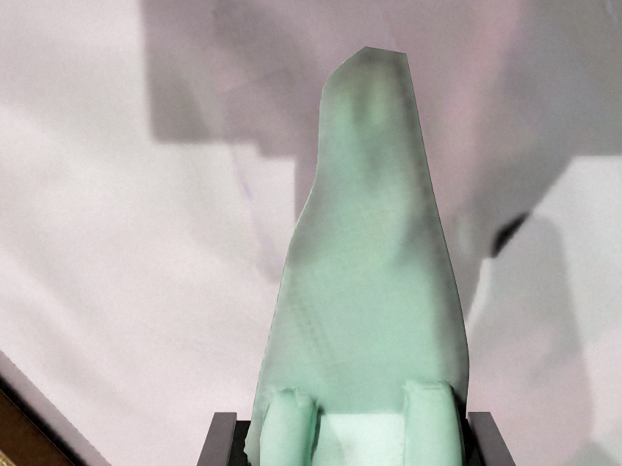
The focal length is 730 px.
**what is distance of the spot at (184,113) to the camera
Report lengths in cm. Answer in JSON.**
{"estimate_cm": 17.6}

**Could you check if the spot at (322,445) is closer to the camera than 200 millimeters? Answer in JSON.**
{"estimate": true}

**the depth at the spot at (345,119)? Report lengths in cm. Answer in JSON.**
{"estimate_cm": 11.2}

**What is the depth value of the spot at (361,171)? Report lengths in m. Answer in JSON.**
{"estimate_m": 0.115}

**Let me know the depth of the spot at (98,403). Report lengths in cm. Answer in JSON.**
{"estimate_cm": 20.4}

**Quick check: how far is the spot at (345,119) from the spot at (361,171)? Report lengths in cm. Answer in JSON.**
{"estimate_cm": 0.9}

